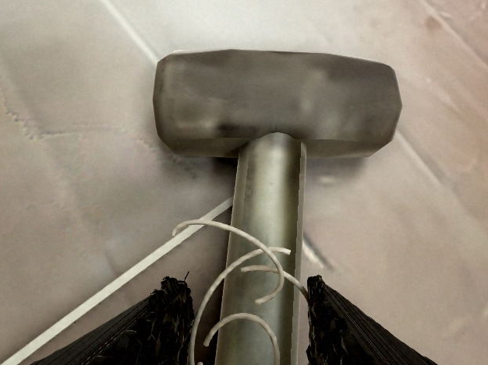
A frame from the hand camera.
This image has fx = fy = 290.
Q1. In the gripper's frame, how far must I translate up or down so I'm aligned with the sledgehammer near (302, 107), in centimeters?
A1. It's 5 cm up in the gripper's frame.

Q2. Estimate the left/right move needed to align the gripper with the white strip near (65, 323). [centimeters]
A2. Maybe 7 cm left.

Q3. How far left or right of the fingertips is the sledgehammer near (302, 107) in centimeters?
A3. Best guess: 2 cm right.

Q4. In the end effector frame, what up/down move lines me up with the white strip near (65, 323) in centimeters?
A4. That's 3 cm down, gripper frame.

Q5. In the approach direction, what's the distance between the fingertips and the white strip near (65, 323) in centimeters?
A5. 3 cm.

